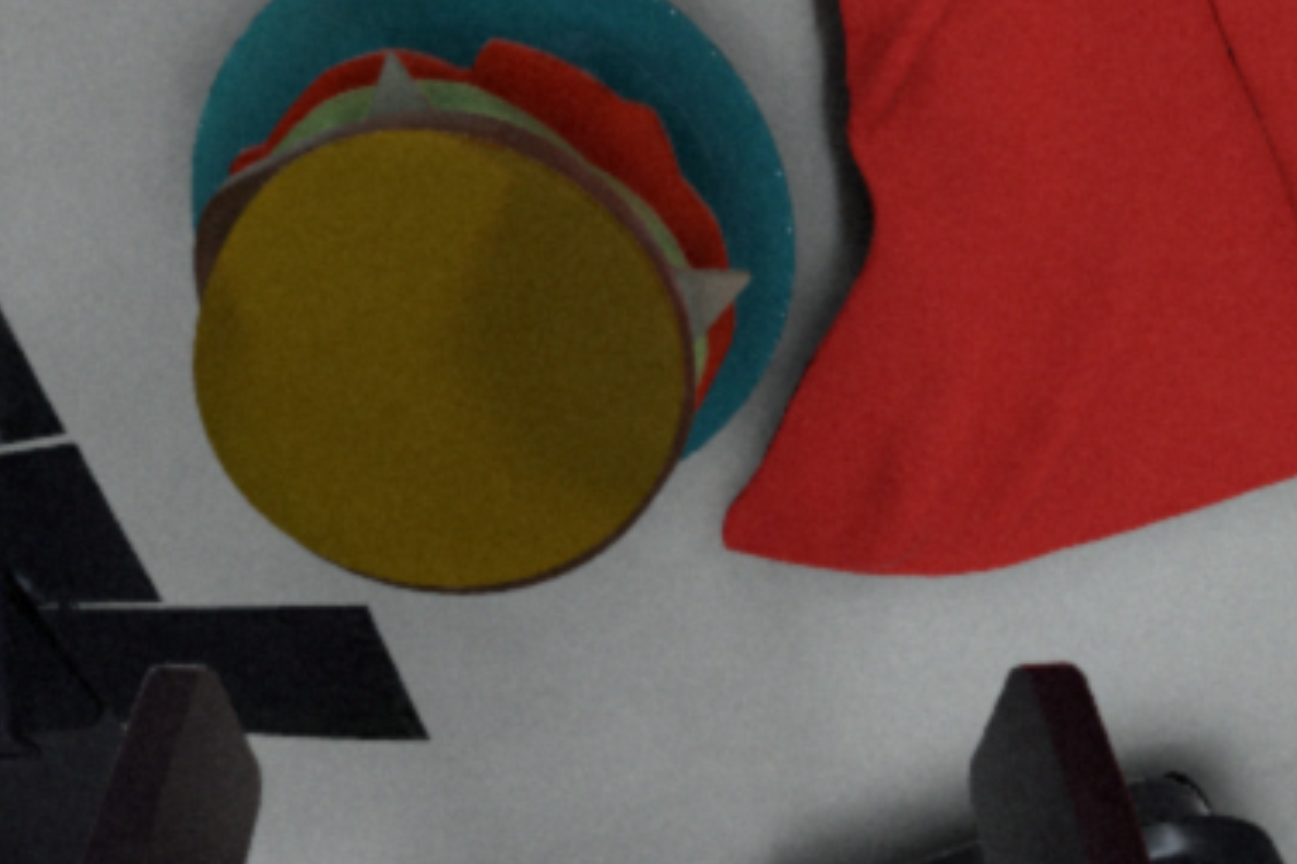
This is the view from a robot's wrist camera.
Could a parallel gripper set to 1in close around the mustard-yellow disc at [366, 287]?
(a) Yes
(b) No
(b) No
what is distance between the tomato slice at [548, 84] and the mustard-yellow disc at [366, 287]
(a) 0.7in
(b) 3.0in
(c) 6.0in
(d) 1.5in
(d) 1.5in
How far is the tomato slice at [548, 84] from me, looking through this camera?
(a) 1.0in
(b) 2.9in
(c) 1.7in
(d) 4.9in
(d) 4.9in
